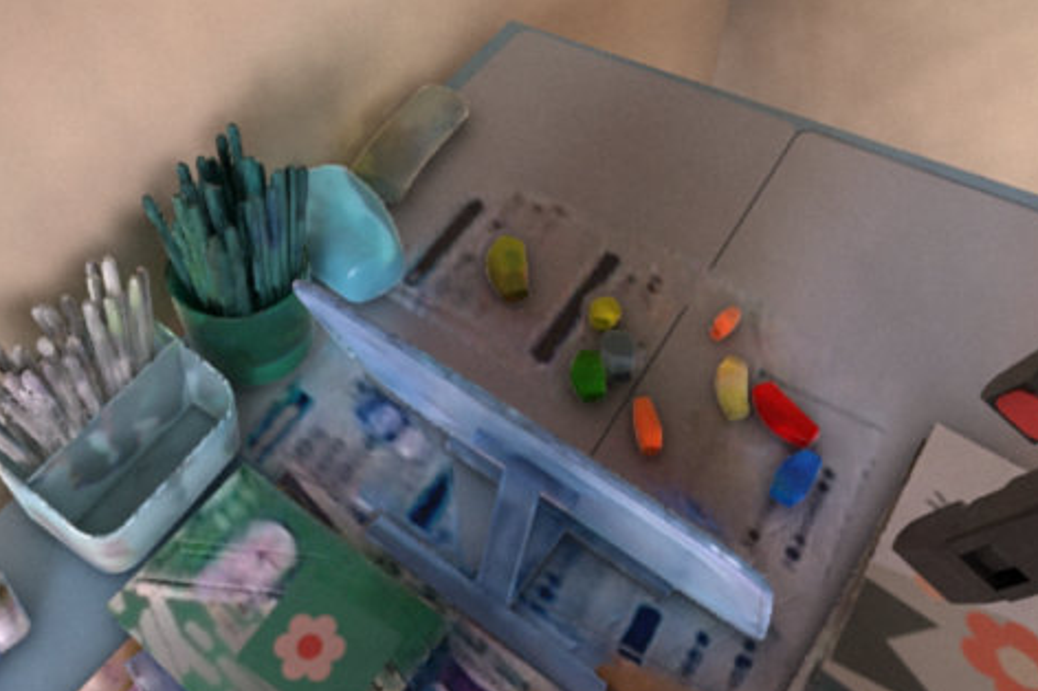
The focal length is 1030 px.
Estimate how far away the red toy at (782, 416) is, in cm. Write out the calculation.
Real size ≈ 5.7 cm
Edge pixels: (754, 388), (811, 445)
Size in pixels = sqrt((811 - 754)^2 + (445 - 388)^2) = 81 px
Distance from the camera = focal length * real size / size in pixels = 1030 * 5.7 / 81 = 72.5 cm
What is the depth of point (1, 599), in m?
0.638
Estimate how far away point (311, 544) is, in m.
0.676
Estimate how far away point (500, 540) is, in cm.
63.8
